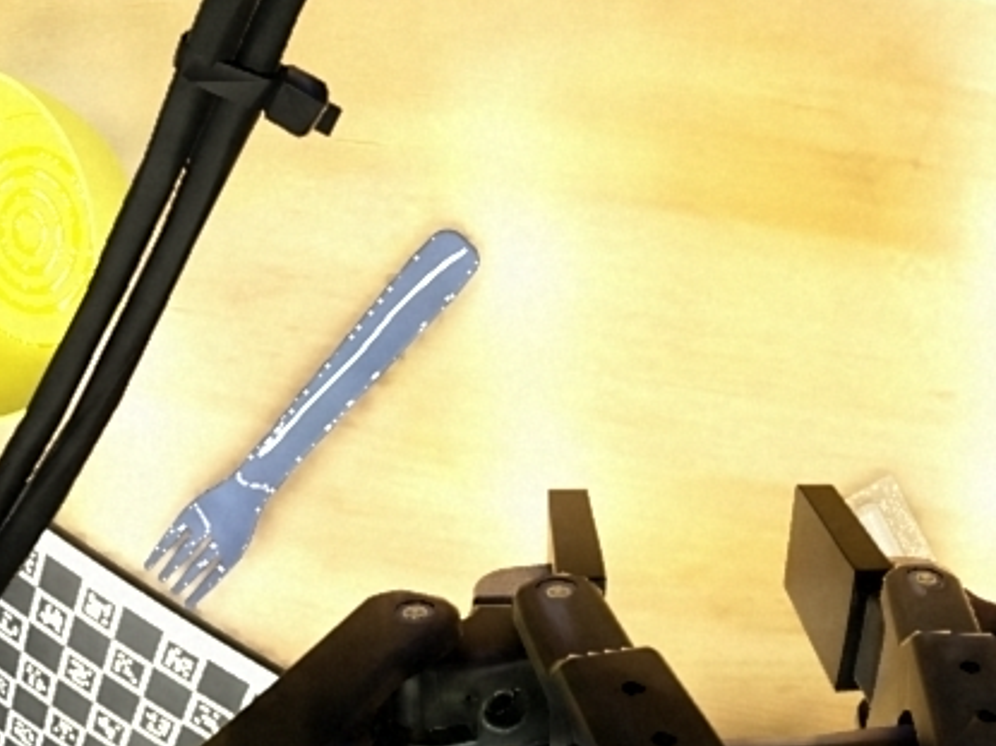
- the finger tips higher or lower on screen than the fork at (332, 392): lower
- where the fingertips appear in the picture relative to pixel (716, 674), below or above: above
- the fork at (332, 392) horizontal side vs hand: left
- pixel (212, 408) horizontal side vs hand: left
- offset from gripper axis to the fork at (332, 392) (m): left: 0.092; down: 0.011
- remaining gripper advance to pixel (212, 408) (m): 0.147
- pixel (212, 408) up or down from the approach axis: down
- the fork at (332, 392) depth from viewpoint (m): 0.301
